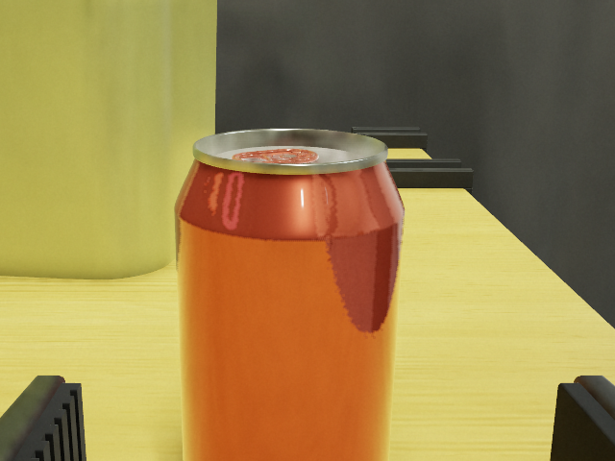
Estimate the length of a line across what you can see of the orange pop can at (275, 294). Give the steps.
True span ≈ 6.0 cm
Opposite edges: (176, 294), (399, 294)
Span in pixels = 399 - 176 = 223 px
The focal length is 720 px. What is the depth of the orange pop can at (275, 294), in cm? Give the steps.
Depth = focal length · true span / span in pixels = 720 · 6.0 / 223 = 19.4 cm
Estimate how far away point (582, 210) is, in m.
1.545
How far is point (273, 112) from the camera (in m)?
1.292
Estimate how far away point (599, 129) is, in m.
1.491
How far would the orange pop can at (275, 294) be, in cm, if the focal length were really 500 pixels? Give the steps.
Depth = focal length · true span / span in pixels = 500 · 6.0 / 223 = 13.5 cm
